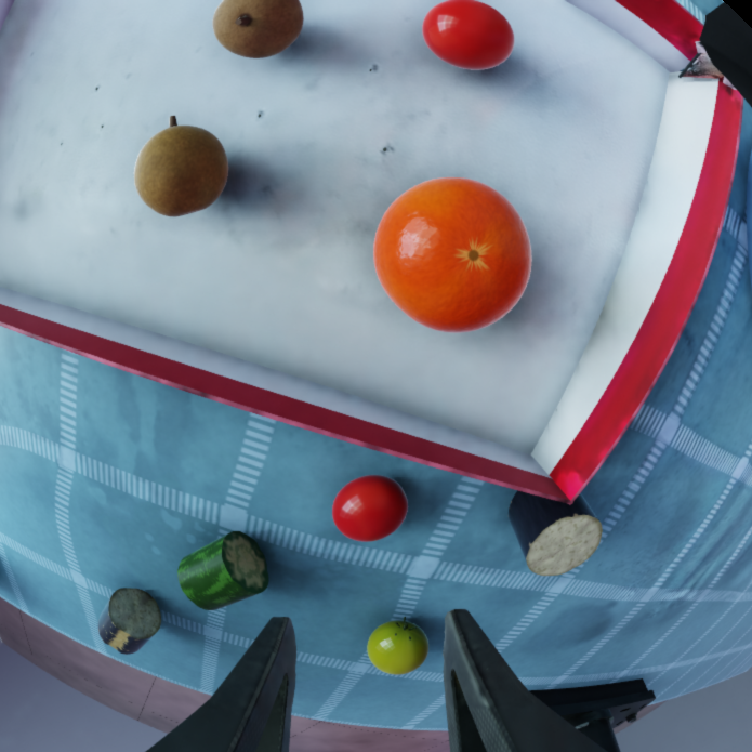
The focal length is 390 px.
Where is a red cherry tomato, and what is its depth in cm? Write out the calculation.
Pixel: (356, 511)
Endpoints: (335, 525), (403, 491)
Size in the image = √((403 − 335)² + (525 − 491)²) = 76 px
Physical size ≈ 2.8 cm
Distance from the camera = focal length × physical size ÷ size in the image = 390 × 2.8 ÷ 76 = 14.4 cm
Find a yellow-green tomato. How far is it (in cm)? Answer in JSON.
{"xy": [391, 657], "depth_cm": 16.6}
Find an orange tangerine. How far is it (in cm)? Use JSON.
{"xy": [466, 238], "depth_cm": 7.9}
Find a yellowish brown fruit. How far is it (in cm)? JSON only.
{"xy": [185, 154], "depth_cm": 7.9}
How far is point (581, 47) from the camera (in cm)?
7.5
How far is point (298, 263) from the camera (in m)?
0.118
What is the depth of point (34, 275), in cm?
11.8
